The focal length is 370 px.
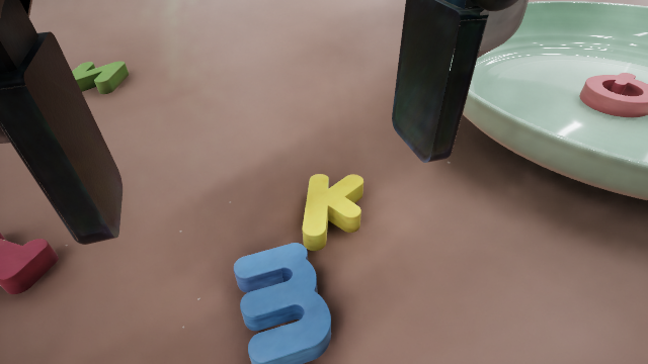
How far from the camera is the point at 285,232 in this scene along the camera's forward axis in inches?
5.54

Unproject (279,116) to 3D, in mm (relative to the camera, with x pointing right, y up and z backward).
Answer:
(-24, 36, -206)

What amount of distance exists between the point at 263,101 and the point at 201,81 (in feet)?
0.17

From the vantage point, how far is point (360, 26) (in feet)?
1.05

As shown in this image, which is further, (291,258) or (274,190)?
(274,190)

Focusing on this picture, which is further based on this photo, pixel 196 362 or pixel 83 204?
pixel 196 362

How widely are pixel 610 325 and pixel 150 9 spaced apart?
1.387 feet

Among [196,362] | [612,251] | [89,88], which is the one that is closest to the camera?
[196,362]

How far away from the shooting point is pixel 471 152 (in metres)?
0.18

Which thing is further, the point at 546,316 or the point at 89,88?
the point at 89,88

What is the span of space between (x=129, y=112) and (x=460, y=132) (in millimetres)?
182

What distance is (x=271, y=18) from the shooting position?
34.1cm

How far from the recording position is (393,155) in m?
0.18

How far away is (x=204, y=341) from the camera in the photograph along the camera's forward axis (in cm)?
10.9

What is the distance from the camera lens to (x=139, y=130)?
19.7 cm

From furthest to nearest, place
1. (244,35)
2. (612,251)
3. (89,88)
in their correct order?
(244,35), (89,88), (612,251)

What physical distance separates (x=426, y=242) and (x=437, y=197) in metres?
0.03

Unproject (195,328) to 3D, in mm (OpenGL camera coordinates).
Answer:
(-38, -44, -112)

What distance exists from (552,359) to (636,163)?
0.07 m

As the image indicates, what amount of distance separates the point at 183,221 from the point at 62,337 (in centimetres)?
5.2

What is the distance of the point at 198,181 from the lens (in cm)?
16.4

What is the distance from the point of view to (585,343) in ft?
0.35

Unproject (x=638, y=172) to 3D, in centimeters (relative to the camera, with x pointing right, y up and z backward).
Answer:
(10.5, 0.3, -12.5)
